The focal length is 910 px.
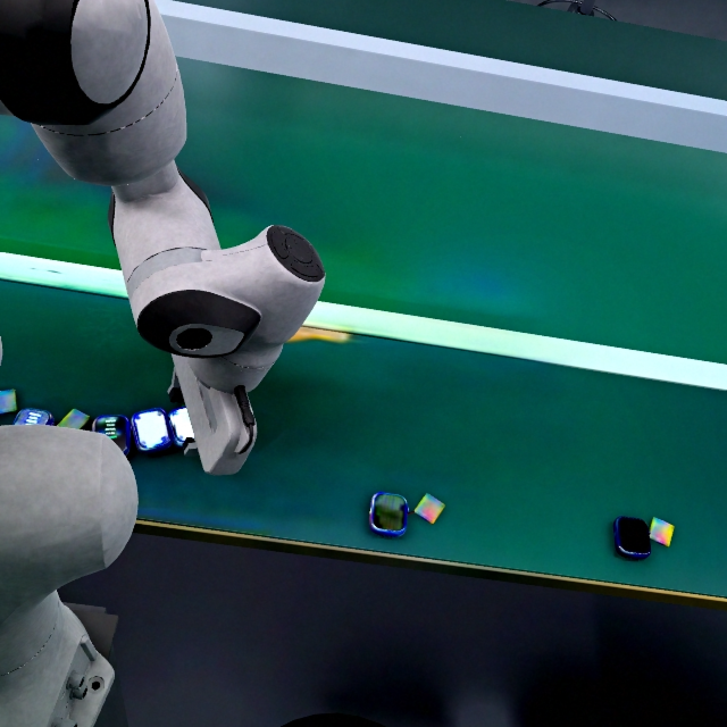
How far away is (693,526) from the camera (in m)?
1.094

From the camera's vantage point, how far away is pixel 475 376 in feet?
3.856

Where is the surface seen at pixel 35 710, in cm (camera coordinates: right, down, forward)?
(-27.9, 29.5, 77.5)

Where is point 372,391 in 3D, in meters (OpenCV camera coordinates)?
(0.011, 0.035, 1.136)

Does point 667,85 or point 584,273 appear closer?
point 584,273

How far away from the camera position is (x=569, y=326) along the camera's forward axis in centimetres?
125.2

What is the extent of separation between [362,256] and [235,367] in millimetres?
409

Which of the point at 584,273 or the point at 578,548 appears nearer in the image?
the point at 578,548

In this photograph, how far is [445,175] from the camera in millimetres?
1394

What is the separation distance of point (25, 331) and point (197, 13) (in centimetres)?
61.1

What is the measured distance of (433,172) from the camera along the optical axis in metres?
1.394

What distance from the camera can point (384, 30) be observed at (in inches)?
62.67

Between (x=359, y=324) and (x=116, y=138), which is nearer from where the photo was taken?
(x=116, y=138)

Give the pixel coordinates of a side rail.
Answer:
(501, 339)

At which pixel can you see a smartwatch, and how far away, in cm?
(158, 437), 103.3 cm

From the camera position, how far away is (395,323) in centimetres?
120.2

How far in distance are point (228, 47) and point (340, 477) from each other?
763mm

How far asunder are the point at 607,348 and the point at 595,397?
3.33 inches

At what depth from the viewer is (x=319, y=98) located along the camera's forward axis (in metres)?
1.455
